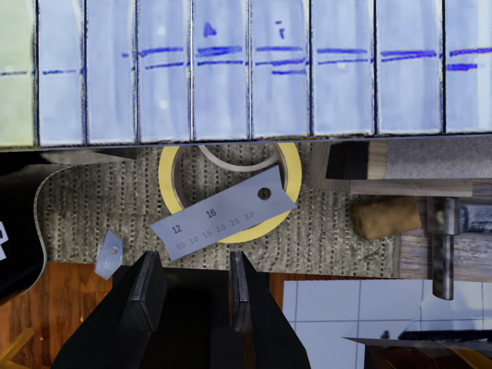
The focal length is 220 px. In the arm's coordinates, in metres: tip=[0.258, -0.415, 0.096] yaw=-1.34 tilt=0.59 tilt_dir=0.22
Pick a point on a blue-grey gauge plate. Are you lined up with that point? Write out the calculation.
Blue-grey gauge plate: pixel (183, 230)
Spot straight below the gripper: (203, 236)
Gap right in the picture ≈ -0.014 m
Gap up in the picture ≈ 0.004 m
Picture right, in the arm's axes = (cos(yaw), sin(yaw)) = (cos(-1.34), sin(-1.34)) = (0.229, -0.973)
Picture up, in the arm's axes = (-sin(yaw), cos(yaw)) = (0.973, 0.229)
Move = gap right × picture right + gap up × picture up = -0.014 × (0.229, -0.973) + 0.004 × (0.973, 0.229) = (0.001, 0.015) m
Goal = tip + move = (0.258, -0.415) + (0.001, 0.015) = (0.259, -0.400) m
Length of the move = √(0.001² + 0.015²) = 0.015 m
Lined up (within 0.02 m)? 0.015 < 0.02, so yes
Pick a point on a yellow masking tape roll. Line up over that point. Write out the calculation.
Yellow masking tape roll: pixel (170, 191)
Spot straight below the gripper: (203, 236)
Gap right in the picture ≈ -0.022 m
Gap up in the picture ≈ 0.033 m
Picture right, in the arm's axes = (cos(yaw), sin(yaw)) = (cos(-1.34), sin(-1.34)) = (0.229, -0.973)
Picture up, in the arm's axes = (-sin(yaw), cos(yaw)) = (0.973, 0.229)
Move = gap right × picture right + gap up × picture up = -0.022 × (0.229, -0.973) + 0.033 × (0.973, 0.229) = (0.027, 0.029) m
Goal = tip + move = (0.258, -0.415) + (0.027, 0.029) = (0.285, -0.386) m
Length of the move = √(0.027² + 0.029²) = 0.040 m
Already lined up (within 0.02 m)? 0.040 ≥ 0.02, so no
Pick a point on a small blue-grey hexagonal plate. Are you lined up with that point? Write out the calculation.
Small blue-grey hexagonal plate: pixel (108, 260)
Spot straight below the gripper: (203, 236)
Gap right in the picture ≈ -0.077 m
Gap up in the picture ≈ -0.024 m
Picture right, in the arm's axes = (cos(yaw), sin(yaw)) = (cos(-1.34), sin(-1.34)) = (0.229, -0.973)
Picture up, in the arm's axes = (-sin(yaw), cos(yaw)) = (0.973, 0.229)
Move = gap right × picture right + gap up × picture up = -0.077 × (0.229, -0.973) + (-0.024) × (0.973, 0.229) = (-0.041, 0.069) m
Goal = tip + move = (0.258, -0.415) + (-0.041, 0.069) = (0.217, -0.346) m
Length of the move = √((-0.041)² + 0.069²) = 0.080 m
Lined up (within 0.02 m)? 0.080 ≥ 0.02, so no
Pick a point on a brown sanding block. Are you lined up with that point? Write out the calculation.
Brown sanding block: pixel (366, 219)
Spot straight below the gripper: (203, 236)
Gap right in the picture ≈ 0.121 m
Gap up in the picture ≈ 0.012 m
Picture right, in the arm's axes = (cos(yaw), sin(yaw)) = (cos(-1.34), sin(-1.34)) = (0.229, -0.973)
Picture up, in the arm's axes = (-sin(yaw), cos(yaw)) = (0.973, 0.229)
Move = gap right × picture right + gap up × picture up = 0.121 × (0.229, -0.973) + 0.012 × (0.973, 0.229) = (0.039, -0.115) m
Goal = tip + move = (0.258, -0.415) + (0.039, -0.115) = (0.297, -0.530) m
Length of the move = √(0.039² + (-0.115)²) = 0.121 m
Lined up (within 0.02 m)? 0.121 ≥ 0.02, so no
